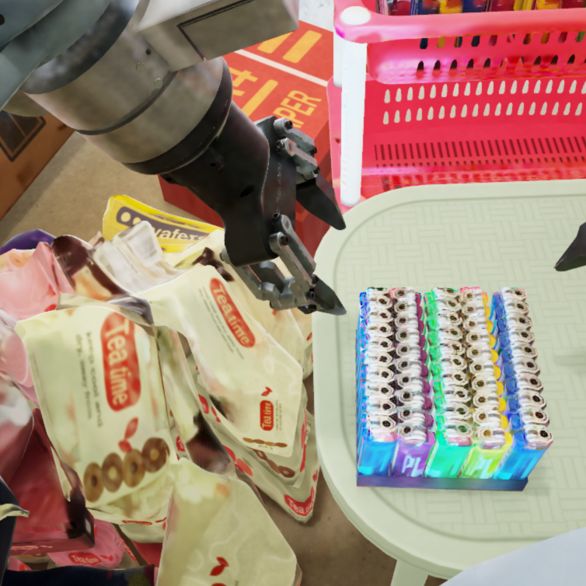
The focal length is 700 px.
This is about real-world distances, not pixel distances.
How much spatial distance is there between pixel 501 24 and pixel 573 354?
307 millimetres

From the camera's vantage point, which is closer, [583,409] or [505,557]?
[505,557]

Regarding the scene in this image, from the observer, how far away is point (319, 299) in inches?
16.63

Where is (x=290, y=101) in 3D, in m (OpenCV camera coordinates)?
(-0.005, -0.317, 1.153)

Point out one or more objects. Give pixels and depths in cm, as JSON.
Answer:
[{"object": "blue lighter", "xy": [383, 441], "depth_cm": 45.4}, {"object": "red basket rack", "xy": [386, 148], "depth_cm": 102.9}, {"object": "cream biscuit pack", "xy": [261, 401], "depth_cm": 78.9}]

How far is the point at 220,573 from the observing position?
0.730m

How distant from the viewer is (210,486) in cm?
74.7

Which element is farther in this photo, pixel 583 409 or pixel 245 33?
pixel 583 409

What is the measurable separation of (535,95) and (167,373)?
66.5 cm

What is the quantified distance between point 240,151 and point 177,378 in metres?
0.488

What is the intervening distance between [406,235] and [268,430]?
275 mm

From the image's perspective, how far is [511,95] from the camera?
3.353 ft

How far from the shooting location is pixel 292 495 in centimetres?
92.7

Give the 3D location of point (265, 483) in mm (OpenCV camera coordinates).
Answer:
(-38, 264, 970)

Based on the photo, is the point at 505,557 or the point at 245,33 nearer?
the point at 505,557

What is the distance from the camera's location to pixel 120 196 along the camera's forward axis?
113.9 centimetres

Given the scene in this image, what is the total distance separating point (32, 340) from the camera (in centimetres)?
69.1

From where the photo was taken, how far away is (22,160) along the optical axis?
1.354m
